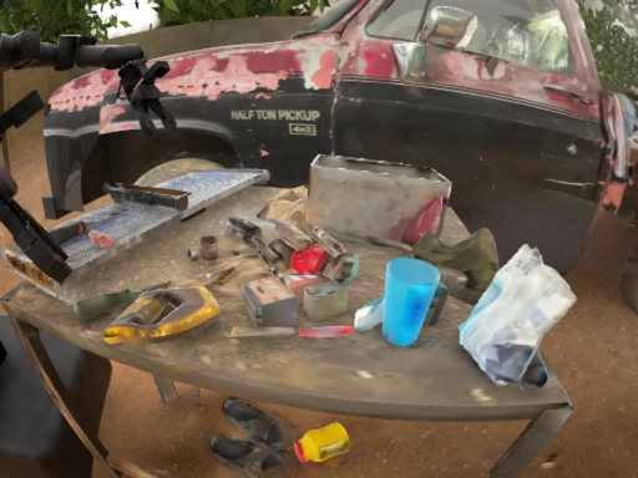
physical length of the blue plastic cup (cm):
12
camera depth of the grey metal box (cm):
65
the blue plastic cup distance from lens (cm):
38
